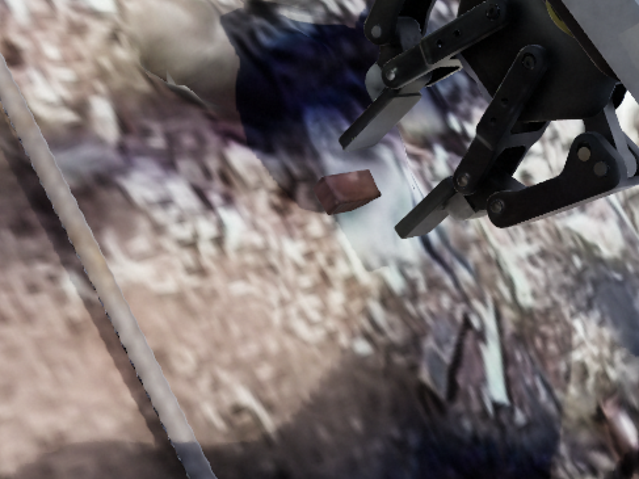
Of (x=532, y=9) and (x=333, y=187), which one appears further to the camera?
(x=333, y=187)

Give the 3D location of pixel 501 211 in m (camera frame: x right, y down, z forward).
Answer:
(0.072, -0.011, 0.494)

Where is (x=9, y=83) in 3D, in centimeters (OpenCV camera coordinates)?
(-11.0, -5.5, 43.6)

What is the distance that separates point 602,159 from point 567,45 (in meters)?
0.04

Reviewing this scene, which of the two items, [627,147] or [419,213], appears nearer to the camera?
[627,147]

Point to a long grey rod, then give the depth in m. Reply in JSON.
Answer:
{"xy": [11, 92], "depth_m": 0.435}

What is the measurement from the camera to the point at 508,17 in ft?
1.57

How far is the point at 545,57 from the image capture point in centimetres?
47.0

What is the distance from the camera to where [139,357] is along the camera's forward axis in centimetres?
41.1

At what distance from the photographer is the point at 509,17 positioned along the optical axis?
479 mm

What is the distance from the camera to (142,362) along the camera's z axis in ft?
1.35

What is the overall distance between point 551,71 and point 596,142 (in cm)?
3.3

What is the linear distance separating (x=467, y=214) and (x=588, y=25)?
0.15 m

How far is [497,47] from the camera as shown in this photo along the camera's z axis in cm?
48.7

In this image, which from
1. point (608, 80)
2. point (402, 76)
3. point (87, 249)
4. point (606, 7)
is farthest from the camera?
point (402, 76)

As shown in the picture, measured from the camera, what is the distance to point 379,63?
0.53 metres

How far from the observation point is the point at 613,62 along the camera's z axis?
36.7cm

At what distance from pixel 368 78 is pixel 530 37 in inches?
3.28
